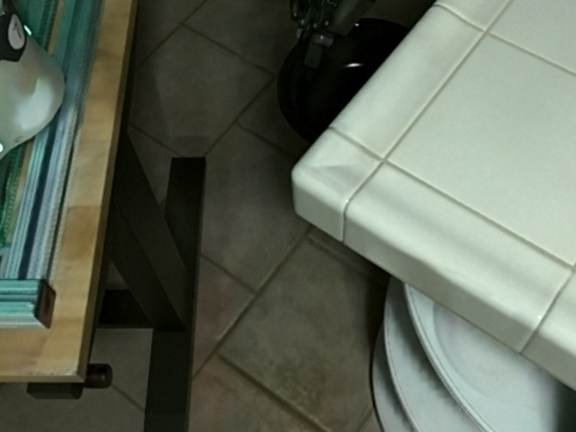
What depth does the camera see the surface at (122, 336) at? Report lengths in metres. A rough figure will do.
1.5 m
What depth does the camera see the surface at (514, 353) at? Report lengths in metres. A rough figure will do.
0.8 m
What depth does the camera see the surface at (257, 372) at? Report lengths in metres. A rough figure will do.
1.4 m
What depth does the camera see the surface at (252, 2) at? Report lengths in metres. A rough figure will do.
1.9 m
